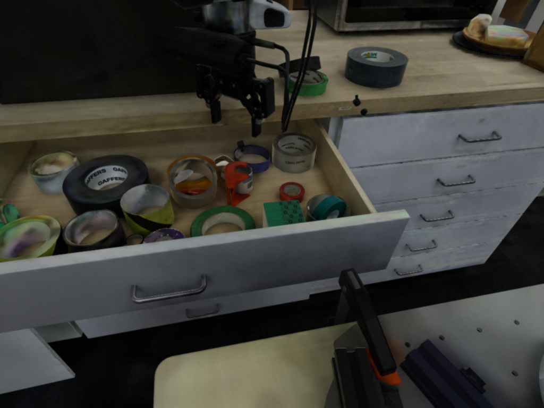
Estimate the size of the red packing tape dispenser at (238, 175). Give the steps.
Actual size ≈ 8.7 cm
Edges: (237, 161), (240, 201)
Size in pixels = √((240 - 237)² + (201 - 161)²) = 40 px
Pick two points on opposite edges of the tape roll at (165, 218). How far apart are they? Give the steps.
Actual size ≈ 8.3 cm
Edges: (125, 217), (170, 199)
Size in pixels = √((170 - 125)² + (217 - 199)²) = 48 px
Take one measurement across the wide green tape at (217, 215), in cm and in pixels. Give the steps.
Actual size ≈ 10.9 cm
Edges: (191, 223), (250, 215)
Size in pixels = √((250 - 191)² + (223 - 215)²) = 60 px
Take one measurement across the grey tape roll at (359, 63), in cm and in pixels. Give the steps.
Actual size ≈ 13.5 cm
Edges: (345, 62), (404, 72)
Size in pixels = √((404 - 345)² + (72 - 62)²) = 60 px
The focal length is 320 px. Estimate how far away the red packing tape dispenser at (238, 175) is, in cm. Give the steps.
Depth = focal length · actual size / size in pixels = 320 · 8.7 / 40 = 69.6 cm
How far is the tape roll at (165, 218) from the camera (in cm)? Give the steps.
Depth = focal length · actual size / size in pixels = 320 · 8.3 / 48 = 55.3 cm
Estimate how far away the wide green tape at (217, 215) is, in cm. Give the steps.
Depth = focal length · actual size / size in pixels = 320 · 10.9 / 60 = 58.1 cm
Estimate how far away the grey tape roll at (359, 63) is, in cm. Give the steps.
Depth = focal length · actual size / size in pixels = 320 · 13.5 / 60 = 72.0 cm
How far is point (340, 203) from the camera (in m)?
0.577
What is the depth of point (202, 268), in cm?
48.0
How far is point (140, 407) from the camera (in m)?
1.016
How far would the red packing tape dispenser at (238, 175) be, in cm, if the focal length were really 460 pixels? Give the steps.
Depth = focal length · actual size / size in pixels = 460 · 8.7 / 40 = 100.0 cm
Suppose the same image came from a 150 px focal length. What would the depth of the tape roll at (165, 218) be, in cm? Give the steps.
Depth = focal length · actual size / size in pixels = 150 · 8.3 / 48 = 25.9 cm
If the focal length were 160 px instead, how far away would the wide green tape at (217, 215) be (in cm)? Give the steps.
Depth = focal length · actual size / size in pixels = 160 · 10.9 / 60 = 29.1 cm
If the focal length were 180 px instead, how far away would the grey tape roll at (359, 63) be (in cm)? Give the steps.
Depth = focal length · actual size / size in pixels = 180 · 13.5 / 60 = 40.5 cm
